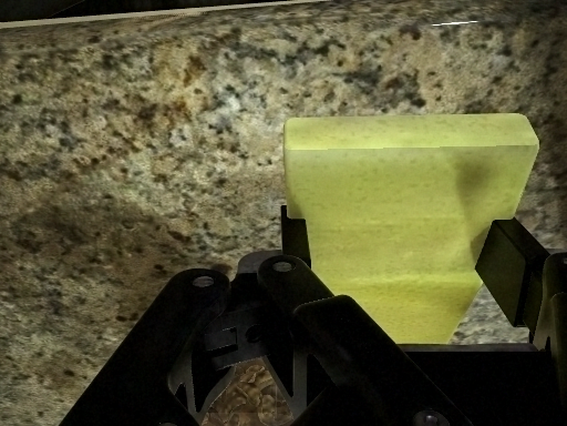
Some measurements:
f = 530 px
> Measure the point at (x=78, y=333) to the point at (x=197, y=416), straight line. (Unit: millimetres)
Roughly 312 mm in a straight line.
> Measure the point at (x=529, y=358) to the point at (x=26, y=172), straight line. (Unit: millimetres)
Roughly 283 mm in a straight line.
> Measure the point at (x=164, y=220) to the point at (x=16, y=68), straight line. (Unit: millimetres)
Roughly 114 mm in a straight line.
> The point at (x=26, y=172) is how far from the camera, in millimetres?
Looks like 299 mm.
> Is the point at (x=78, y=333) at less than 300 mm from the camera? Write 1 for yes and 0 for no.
0
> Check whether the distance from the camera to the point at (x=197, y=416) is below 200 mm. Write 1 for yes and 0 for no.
1
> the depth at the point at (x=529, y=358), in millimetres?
Somewhere near 97 mm.
